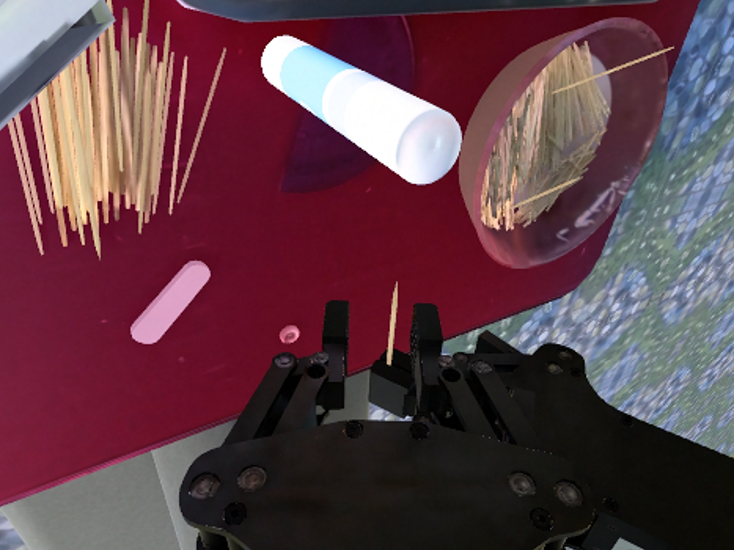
Measured in 3D, the distance from the surface at column 450, row 456 to the surface at column 275, row 80 is 15.0 cm.
Relative to the surface at column 216, row 503, the surface at column 275, row 80 is further back by 8.6 cm.
The surface at column 307, row 93 appears at a camera distance of 16.7 cm.
The distance from the camera to the surface at column 543, row 172 is 31.2 cm.
Straight-line distance, the surface at column 216, row 503 to the surface at column 307, row 93: 12.7 cm.
The camera is separated from the surface at column 525, row 393 by 14.0 cm.
